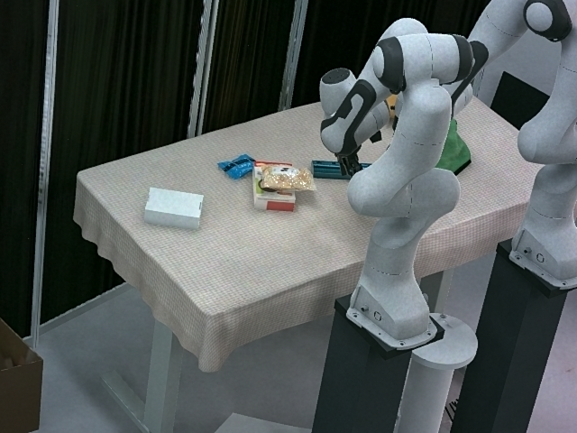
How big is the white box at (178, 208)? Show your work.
Real size ≈ 13.4 cm
Endpoints: (146, 204), (201, 212)
Apparent size = √((201 - 146)² + (212 - 204)²) = 56 px
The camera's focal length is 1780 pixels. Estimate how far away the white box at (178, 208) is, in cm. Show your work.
Distance = focal length · real size / apparent size = 1780 · 13.4 / 56 = 425.9 cm
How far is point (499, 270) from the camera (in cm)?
445.2
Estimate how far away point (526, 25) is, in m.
4.157
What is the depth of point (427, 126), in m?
3.754
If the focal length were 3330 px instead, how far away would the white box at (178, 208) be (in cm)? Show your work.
Distance = focal length · real size / apparent size = 3330 · 13.4 / 56 = 796.8 cm
